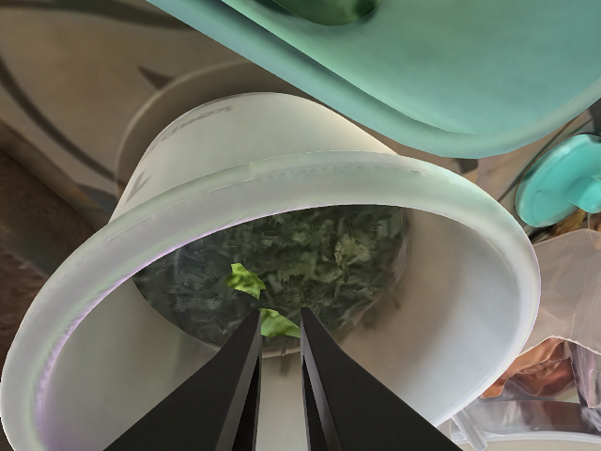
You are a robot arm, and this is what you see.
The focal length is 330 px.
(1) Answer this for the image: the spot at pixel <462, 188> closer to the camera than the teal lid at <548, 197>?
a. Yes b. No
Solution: a
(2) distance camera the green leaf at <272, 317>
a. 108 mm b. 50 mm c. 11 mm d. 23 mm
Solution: a
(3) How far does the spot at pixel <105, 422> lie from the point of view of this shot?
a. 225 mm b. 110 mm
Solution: b
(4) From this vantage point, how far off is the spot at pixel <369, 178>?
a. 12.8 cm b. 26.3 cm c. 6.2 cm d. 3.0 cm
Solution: c
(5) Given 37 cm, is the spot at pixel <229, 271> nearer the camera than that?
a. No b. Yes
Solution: b
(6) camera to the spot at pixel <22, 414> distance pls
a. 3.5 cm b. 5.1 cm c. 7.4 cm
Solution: c
